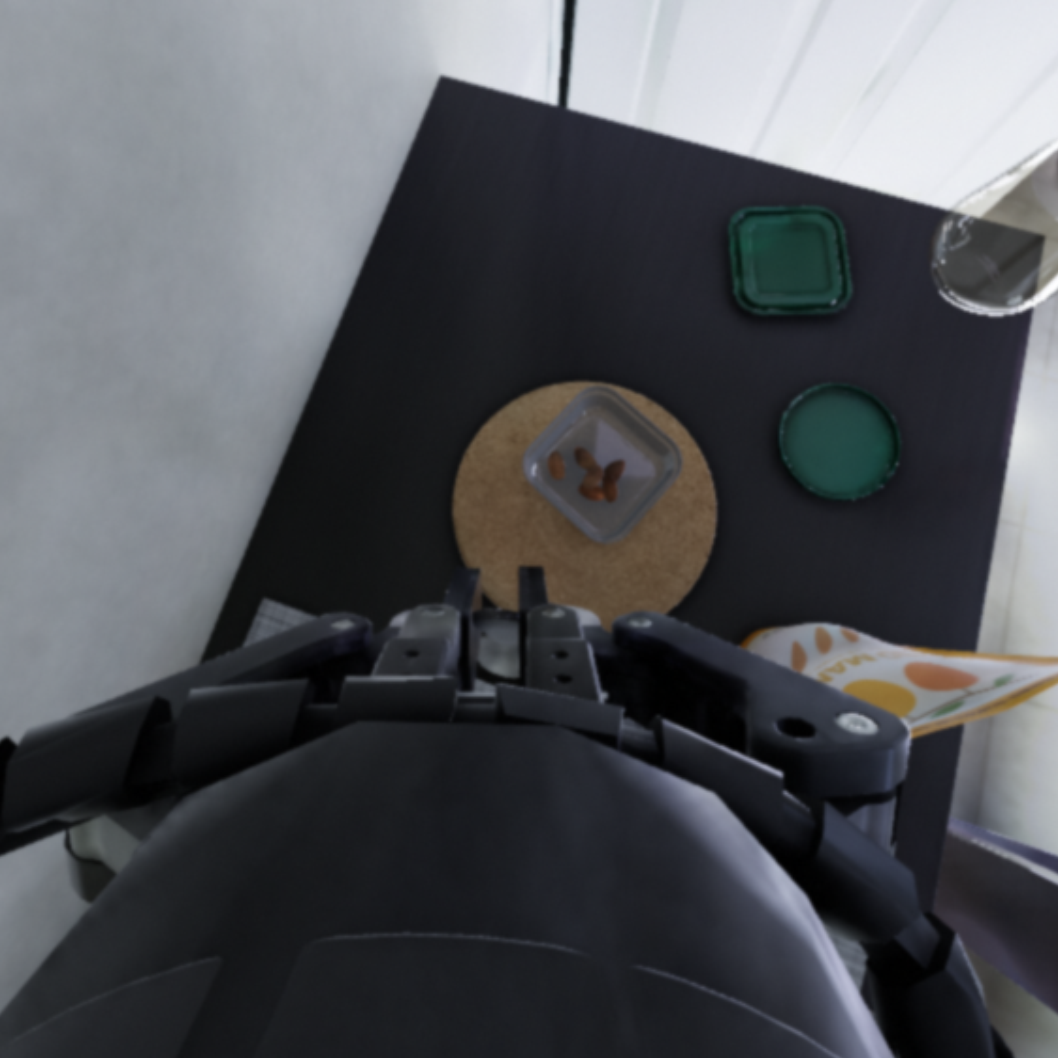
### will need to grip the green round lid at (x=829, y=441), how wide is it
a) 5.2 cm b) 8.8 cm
b

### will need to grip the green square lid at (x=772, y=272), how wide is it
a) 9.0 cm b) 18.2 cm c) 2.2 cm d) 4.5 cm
a

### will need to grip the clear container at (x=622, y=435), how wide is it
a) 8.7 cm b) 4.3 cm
a

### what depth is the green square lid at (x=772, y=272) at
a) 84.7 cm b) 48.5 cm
b

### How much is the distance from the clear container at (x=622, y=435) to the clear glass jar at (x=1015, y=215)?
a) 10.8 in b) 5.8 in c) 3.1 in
a

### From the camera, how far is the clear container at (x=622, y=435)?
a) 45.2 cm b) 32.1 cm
a

